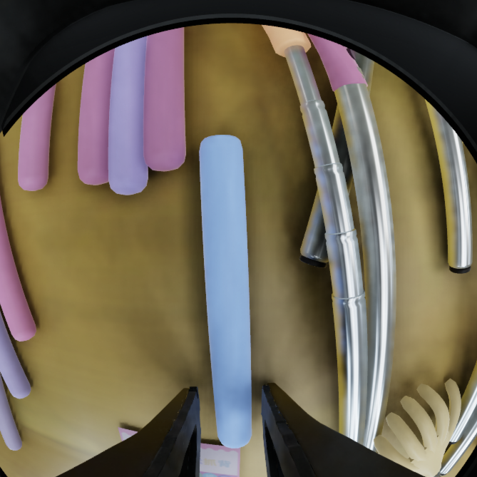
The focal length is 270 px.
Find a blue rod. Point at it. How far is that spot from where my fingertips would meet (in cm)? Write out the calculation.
Where the fingertips would meet: at (230, 399), depth ≈ 8.8 cm
Blue rod: at (219, 189), depth ≈ 7.2 cm
Forward = object depth - fingertip depth = 7.2 - 8.8 = -1.6 cm
Right of the fingertips ≈ -0.3 cm
Down from the fingertips ≈ -7.0 cm
Straight-line distance = √(forward² + right² + down²) = √((-1.6)² + (-0.3)² + (-7.0)²) = 7.2 cm
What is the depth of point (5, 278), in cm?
8.9
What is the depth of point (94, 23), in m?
0.012
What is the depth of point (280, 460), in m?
0.049
